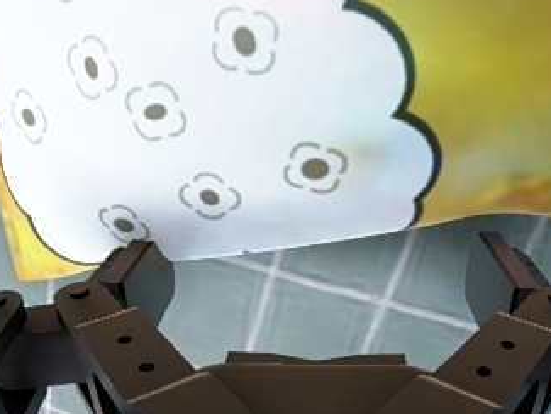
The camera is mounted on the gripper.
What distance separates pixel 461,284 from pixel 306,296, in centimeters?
~5.2cm

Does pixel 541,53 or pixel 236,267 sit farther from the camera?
pixel 236,267

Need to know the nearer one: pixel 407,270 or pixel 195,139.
pixel 195,139

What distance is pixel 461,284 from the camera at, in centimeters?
~16.6cm

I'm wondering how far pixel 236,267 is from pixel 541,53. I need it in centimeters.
~11.5cm

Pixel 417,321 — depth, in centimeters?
~17.2cm

